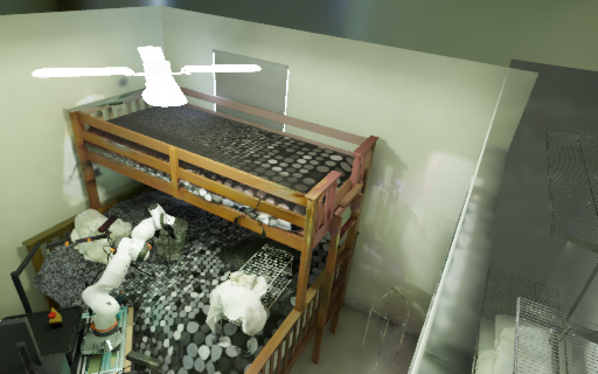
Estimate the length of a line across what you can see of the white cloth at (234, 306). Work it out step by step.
Physical size ≈ 33.4 cm
Edges: (210, 306), (262, 306)
Apparent size = 262 - 210 = 52 px
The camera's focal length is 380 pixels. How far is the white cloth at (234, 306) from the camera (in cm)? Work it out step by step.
Depth = focal length · physical size / apparent size = 380 · 33.4 / 52 = 244.1 cm
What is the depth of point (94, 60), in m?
3.049
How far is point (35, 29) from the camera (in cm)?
261.5
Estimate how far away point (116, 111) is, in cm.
337.8
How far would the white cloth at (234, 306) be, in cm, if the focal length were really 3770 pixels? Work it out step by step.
Depth = focal length · physical size / apparent size = 3770 · 33.4 / 52 = 2421.5 cm
